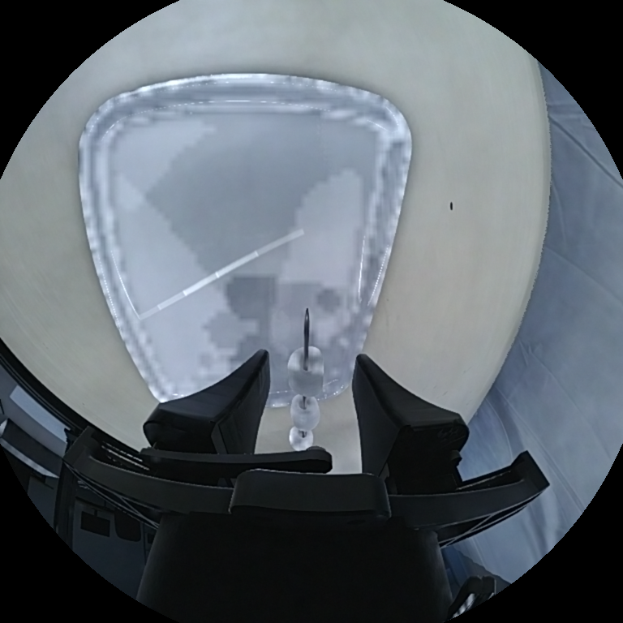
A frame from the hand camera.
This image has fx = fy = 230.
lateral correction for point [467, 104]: Right.
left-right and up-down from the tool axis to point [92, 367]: 218 millimetres left; 38 millimetres down.
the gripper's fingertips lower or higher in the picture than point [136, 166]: Lower.
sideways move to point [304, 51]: 5 millimetres left.
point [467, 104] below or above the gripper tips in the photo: Above.
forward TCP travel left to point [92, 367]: 17 millimetres.
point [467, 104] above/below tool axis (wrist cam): 179 millimetres up.
